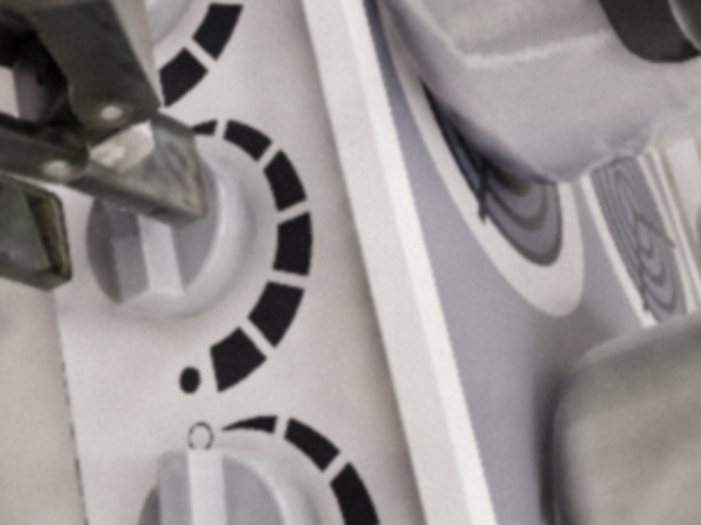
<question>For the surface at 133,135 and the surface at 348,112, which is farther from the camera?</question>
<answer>the surface at 348,112</answer>
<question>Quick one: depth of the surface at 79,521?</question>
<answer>~0.278 m</answer>
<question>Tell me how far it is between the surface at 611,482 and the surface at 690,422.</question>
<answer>~0.018 m</answer>
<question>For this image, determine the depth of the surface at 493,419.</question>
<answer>~0.239 m</answer>
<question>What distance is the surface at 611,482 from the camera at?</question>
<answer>~0.235 m</answer>
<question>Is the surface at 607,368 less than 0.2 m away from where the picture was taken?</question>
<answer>no</answer>
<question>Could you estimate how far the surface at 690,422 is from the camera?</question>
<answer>~0.233 m</answer>
